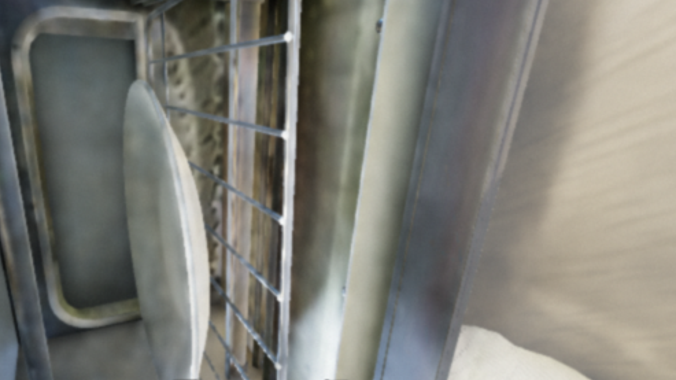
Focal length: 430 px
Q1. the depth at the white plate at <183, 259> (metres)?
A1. 0.22

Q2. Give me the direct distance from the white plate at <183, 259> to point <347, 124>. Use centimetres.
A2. 11

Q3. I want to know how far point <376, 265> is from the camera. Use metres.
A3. 0.17

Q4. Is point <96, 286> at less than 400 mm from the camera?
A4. yep

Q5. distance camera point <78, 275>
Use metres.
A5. 0.30

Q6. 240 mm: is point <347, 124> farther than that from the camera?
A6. nope

